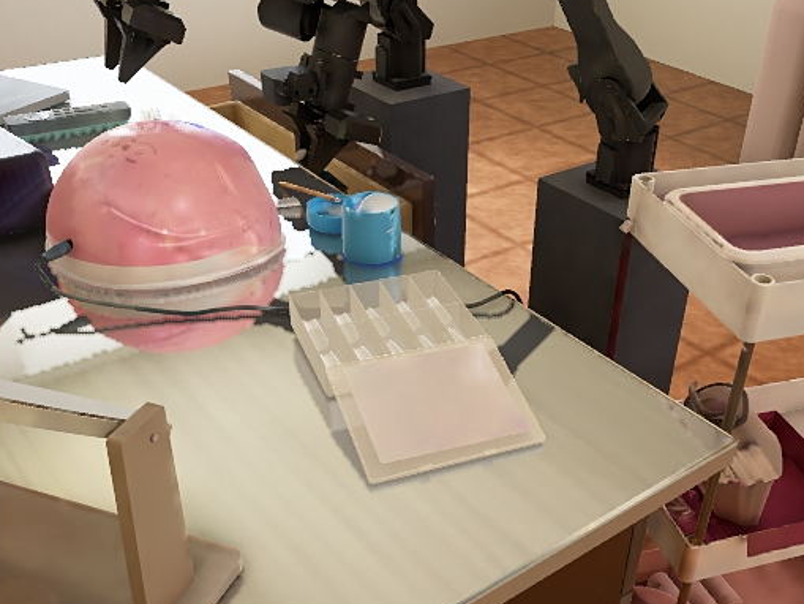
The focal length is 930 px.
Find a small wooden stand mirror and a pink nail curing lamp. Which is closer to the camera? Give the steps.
Small wooden stand mirror: pixel (49, 547), depth ≈ 56.3 cm
Pink nail curing lamp: pixel (130, 195), depth ≈ 80.6 cm
Depths: 56.3 < 80.6
Closer to the camera: small wooden stand mirror
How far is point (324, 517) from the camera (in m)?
0.61
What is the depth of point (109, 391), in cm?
71.1
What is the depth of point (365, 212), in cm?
87.0
